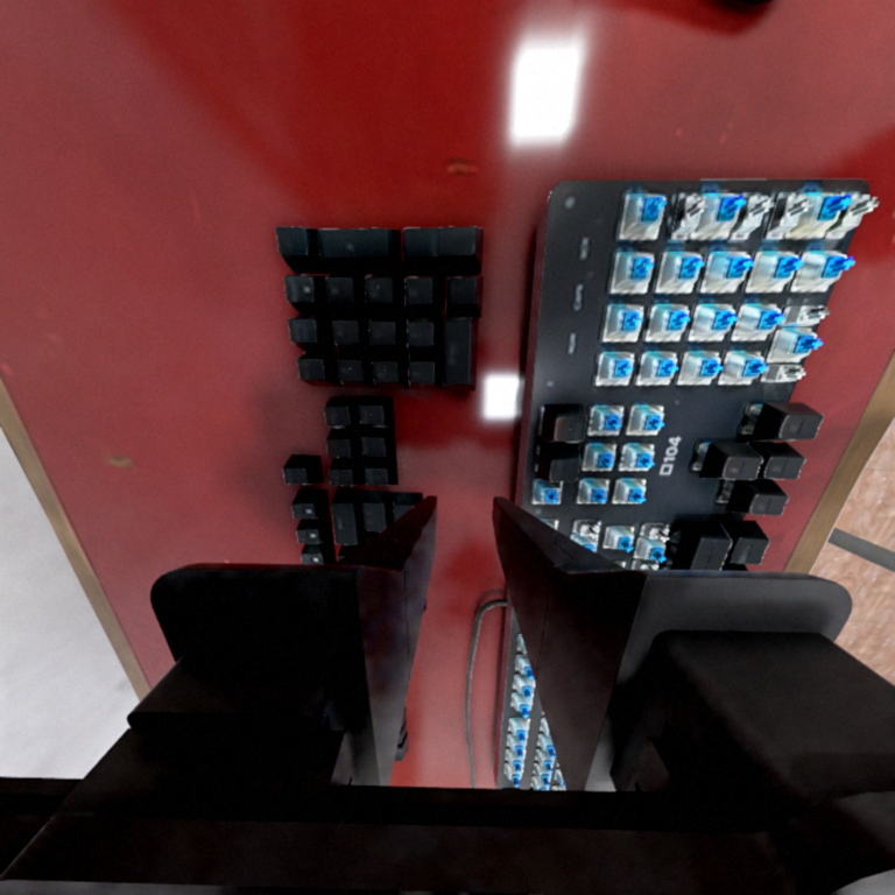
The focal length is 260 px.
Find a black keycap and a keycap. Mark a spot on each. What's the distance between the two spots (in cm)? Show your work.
Black keycap: pixel (305, 465), depth ~ 15.2 cm
Keycap: pixel (321, 367), depth ~ 13.3 cm
Difference in the image plane ~ 5.5 cm
Depth difference = 15.2 - 13.3 = 1.9 cm
Straight-line distance = sqrt(difference in the image plane**2 + depth difference**2) = sqrt(5.5**2 + 1.9**2) = 5.8 cm
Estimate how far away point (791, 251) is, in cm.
10.6
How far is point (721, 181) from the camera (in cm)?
9.9
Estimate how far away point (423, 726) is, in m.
0.234
